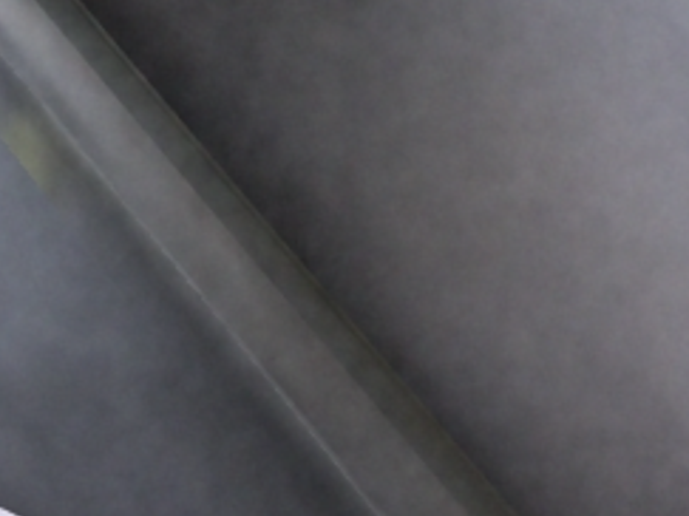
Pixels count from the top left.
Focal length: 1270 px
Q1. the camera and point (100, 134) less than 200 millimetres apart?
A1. yes

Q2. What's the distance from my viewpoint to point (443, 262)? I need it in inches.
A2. 4.7 inches

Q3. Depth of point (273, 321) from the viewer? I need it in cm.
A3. 9.3 centimetres

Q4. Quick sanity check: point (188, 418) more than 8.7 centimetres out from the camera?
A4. yes

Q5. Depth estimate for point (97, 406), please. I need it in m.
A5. 0.132 metres

